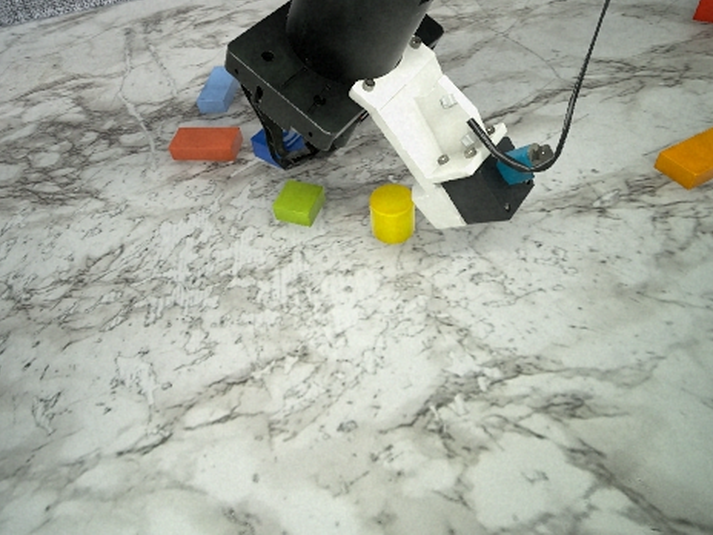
How far does the orange-red block at pixel 183,143 lie from the point of view of this shot? Give it in meters.
0.457
To grasp the lime green block at pixel 298,194, what opening width is needed? Give it in meters.
0.034
How far away does the yellow cylinder at pixel 397,229 sit from the point where this was shot? Give it in meters.
0.349
